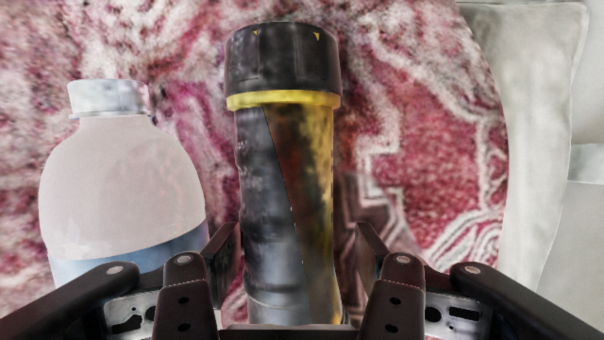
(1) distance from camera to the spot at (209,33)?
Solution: 12.6 centimeters.
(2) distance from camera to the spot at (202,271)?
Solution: 8.1 centimeters.
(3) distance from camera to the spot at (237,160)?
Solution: 11.5 centimeters.
